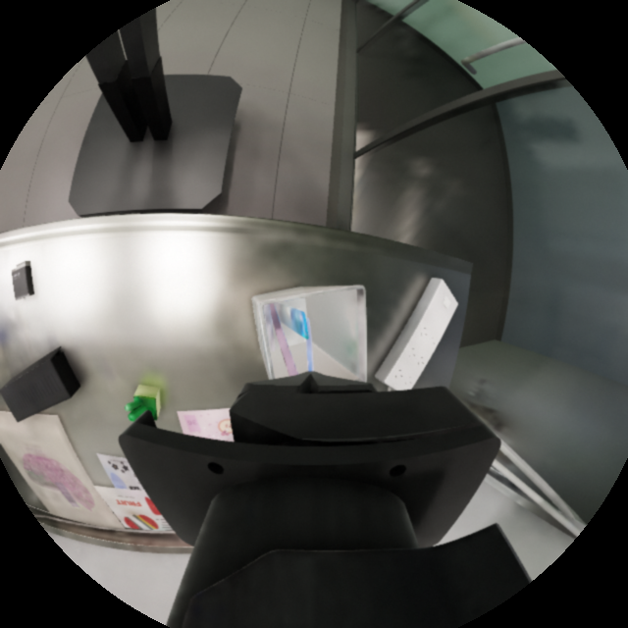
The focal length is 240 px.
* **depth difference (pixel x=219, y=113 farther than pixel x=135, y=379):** 37.4 cm
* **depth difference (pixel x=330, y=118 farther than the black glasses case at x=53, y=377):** 85.4 cm
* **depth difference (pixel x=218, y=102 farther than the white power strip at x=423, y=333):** 22.2 cm
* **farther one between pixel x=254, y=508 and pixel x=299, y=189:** Pixel x=299, y=189
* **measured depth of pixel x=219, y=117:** 60.3 cm
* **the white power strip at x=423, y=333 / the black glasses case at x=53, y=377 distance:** 52.6 cm
